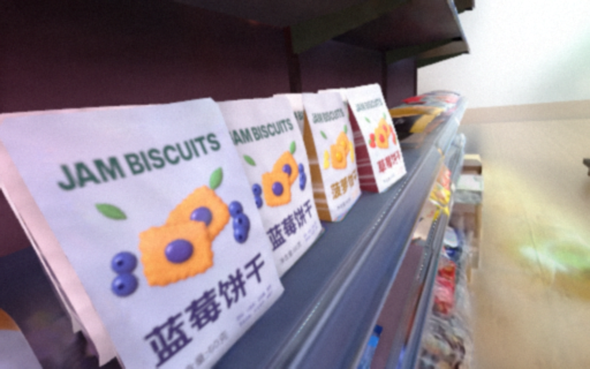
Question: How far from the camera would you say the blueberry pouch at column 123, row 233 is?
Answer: 11.7 centimetres.

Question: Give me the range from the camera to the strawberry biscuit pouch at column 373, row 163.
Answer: 34.4 centimetres.

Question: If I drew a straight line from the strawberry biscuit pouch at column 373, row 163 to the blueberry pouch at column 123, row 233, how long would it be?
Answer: 29.3 centimetres.

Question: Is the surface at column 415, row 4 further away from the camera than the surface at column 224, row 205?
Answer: Yes.

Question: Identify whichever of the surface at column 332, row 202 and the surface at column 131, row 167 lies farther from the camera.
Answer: The surface at column 332, row 202.

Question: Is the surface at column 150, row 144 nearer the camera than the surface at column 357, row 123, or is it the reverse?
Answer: The surface at column 150, row 144.

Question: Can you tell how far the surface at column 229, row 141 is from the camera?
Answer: 16.7 centimetres.

